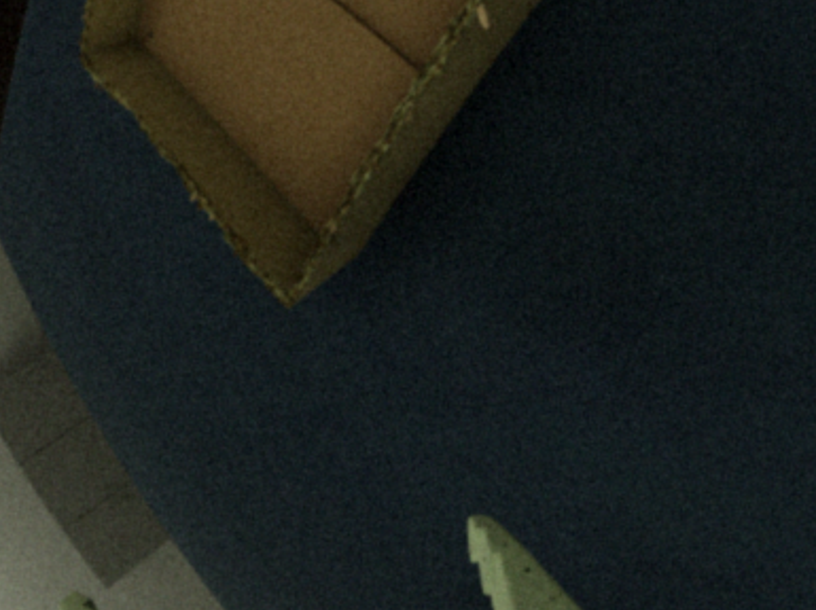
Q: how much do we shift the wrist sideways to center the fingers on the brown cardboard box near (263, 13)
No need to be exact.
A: Roughly 5 cm to the left.
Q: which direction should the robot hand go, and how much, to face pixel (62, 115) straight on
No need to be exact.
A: You'd go 23 cm to the left and 12 cm up.
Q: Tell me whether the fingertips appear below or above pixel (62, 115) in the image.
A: The fingertips appear below pixel (62, 115) in the image.
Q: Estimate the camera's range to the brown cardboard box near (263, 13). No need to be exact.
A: Depth: 17 cm.
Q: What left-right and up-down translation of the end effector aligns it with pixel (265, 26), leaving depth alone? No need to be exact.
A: Move 5 cm to the left and 13 cm up.
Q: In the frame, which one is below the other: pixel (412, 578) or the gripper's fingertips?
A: Pixel (412, 578) appears below the gripper's fingertips in the frame.
